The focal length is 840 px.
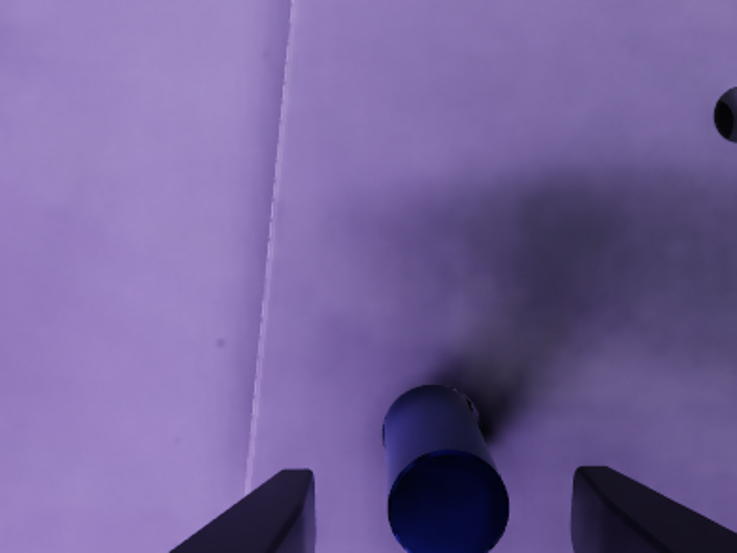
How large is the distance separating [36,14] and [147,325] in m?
0.058

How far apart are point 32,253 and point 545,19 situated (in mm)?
99

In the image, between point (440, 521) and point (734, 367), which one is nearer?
point (440, 521)

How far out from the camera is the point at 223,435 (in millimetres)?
156

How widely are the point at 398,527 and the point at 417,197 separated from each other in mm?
56

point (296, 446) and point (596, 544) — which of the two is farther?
point (296, 446)

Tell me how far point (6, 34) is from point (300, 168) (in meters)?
0.060

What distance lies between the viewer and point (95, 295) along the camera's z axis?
6.09 inches

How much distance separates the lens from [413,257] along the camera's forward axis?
0.140 meters

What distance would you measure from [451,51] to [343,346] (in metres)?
0.051

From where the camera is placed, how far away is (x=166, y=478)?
0.516 feet

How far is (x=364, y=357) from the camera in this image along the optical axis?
0.141 m

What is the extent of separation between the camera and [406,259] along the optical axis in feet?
0.458

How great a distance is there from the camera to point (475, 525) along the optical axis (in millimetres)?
107

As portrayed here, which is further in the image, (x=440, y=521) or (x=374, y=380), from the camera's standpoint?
(x=374, y=380)

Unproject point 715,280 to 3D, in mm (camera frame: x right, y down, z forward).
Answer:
(58, 1, 139)

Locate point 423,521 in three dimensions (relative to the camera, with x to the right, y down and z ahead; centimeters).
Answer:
(0.7, 3.2, 10.7)

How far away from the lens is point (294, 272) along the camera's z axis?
0.460 ft

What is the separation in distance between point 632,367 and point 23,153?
4.47 inches

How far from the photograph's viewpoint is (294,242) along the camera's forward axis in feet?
0.458

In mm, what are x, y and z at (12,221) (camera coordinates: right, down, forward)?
(-65, -10, 154)
